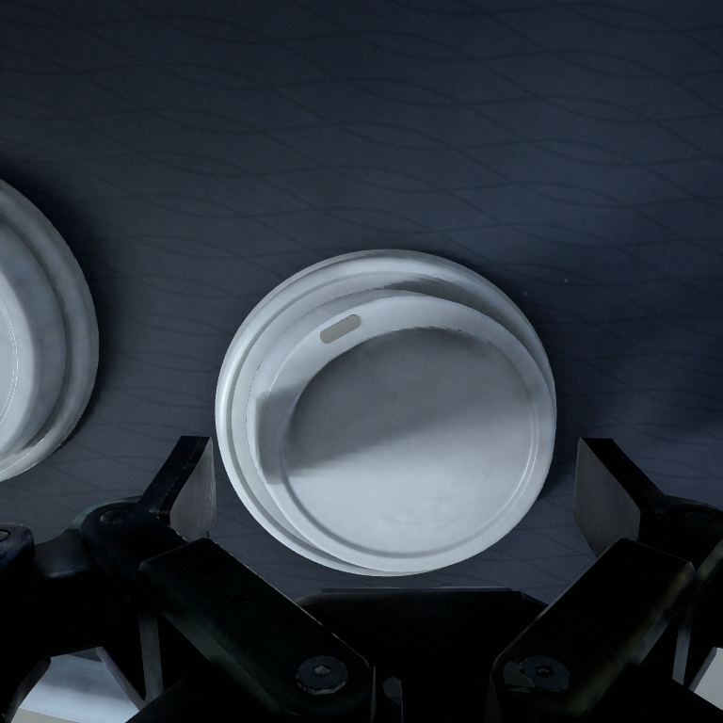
[INFO] closer to camera (the point at (563,688) vs the point at (684,277)): The point at (563,688)
[INFO] the cup lid at (448,474) depth (from camera): 18.3 centimetres
[INFO] the point at (353,121) z-depth: 17.5 centimetres
